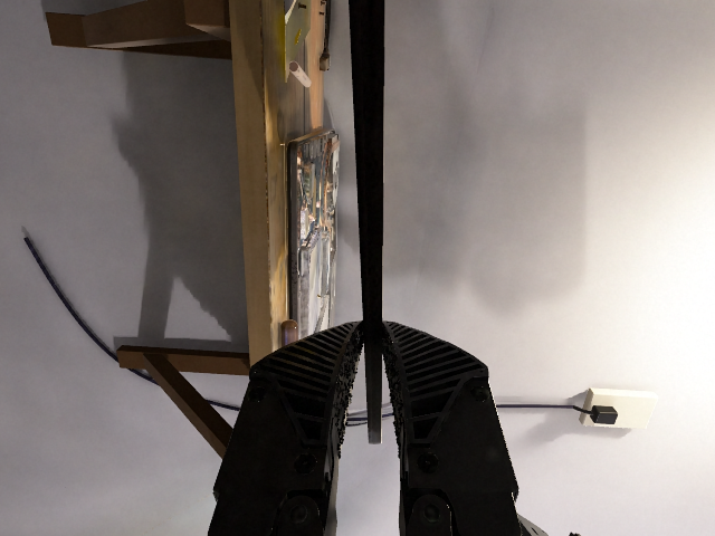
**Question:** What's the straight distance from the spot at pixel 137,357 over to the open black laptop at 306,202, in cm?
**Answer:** 47.0

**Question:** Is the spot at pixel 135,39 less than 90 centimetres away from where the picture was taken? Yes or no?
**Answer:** yes

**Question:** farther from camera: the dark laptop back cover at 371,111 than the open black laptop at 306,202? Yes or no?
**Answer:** no

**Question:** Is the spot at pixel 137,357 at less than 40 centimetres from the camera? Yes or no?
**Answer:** no

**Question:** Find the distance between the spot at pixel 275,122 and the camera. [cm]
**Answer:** 28.3

